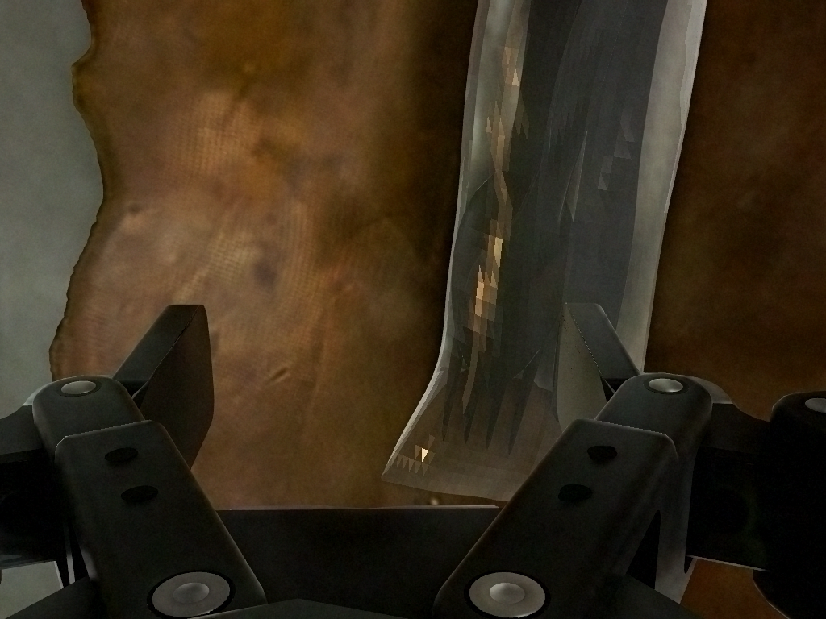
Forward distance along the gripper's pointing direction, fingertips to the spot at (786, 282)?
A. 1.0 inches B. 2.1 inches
B. 2.1 inches
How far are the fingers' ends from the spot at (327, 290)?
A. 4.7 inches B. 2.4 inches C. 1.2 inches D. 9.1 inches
B. 2.4 inches
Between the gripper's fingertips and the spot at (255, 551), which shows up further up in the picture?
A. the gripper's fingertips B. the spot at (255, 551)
A. the gripper's fingertips
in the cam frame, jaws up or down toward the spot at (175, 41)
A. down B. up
B. up
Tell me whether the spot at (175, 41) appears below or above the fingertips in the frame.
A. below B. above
B. above
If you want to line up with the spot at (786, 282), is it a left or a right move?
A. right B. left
A. right
